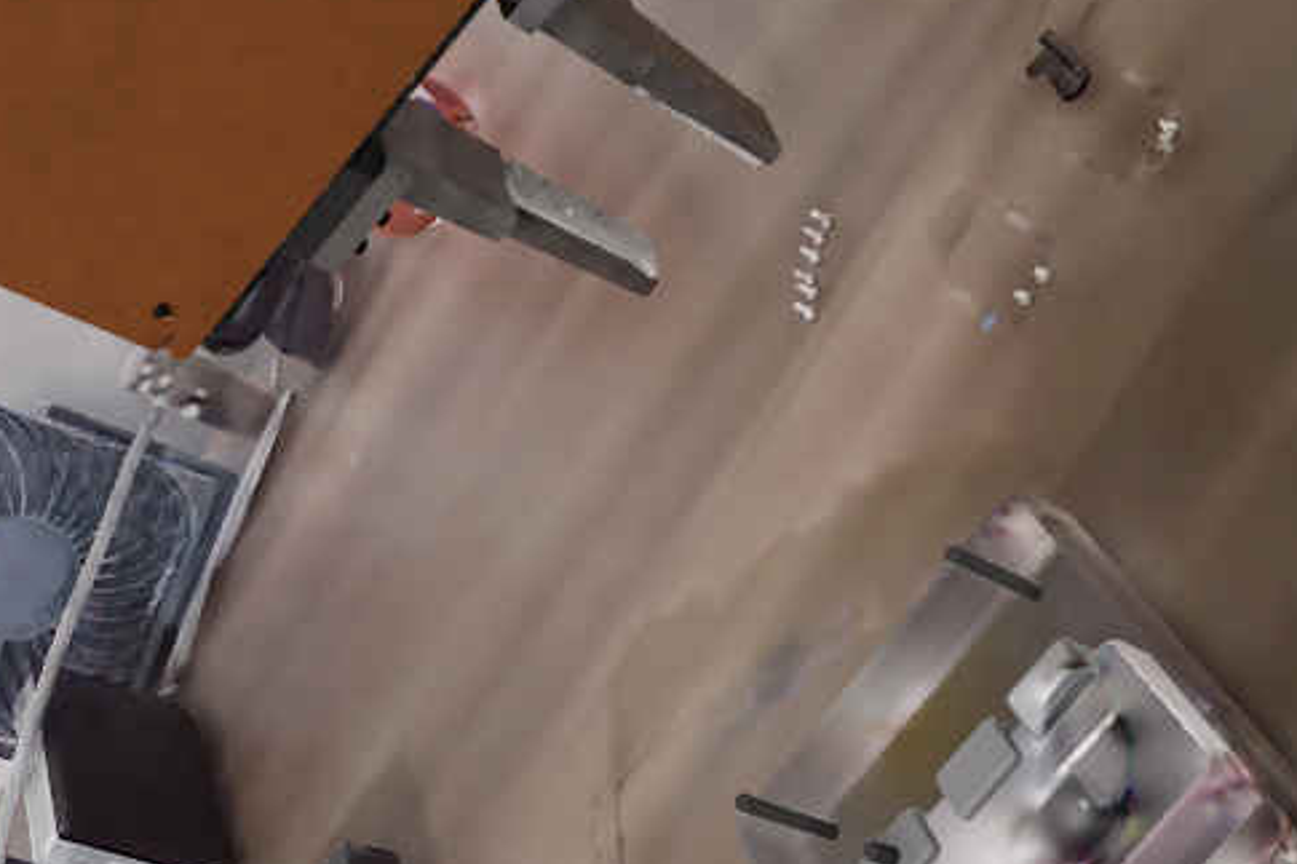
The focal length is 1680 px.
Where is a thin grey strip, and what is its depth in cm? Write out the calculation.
Location: (266, 456)
Endpoints: (163, 695), (291, 388)
Size in the image = √((291 − 163)² + (695 − 388)²) = 333 px
True size ≈ 11.6 cm
Distance = focal length × true size / size in the image = 1680 × 11.6 / 333 = 58.5 cm
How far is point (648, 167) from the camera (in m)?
0.469
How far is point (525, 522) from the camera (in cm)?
44.7
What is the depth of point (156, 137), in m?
0.299
